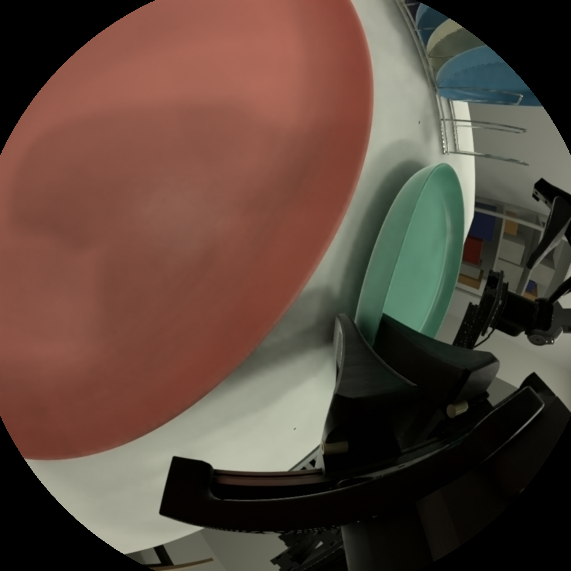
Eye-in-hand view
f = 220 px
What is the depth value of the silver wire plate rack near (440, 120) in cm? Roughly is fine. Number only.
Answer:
13
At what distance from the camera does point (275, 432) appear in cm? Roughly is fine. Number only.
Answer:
12
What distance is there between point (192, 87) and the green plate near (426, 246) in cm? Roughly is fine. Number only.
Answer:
18
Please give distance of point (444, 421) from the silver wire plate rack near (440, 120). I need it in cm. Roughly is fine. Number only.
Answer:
25
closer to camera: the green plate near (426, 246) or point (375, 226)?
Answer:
point (375, 226)
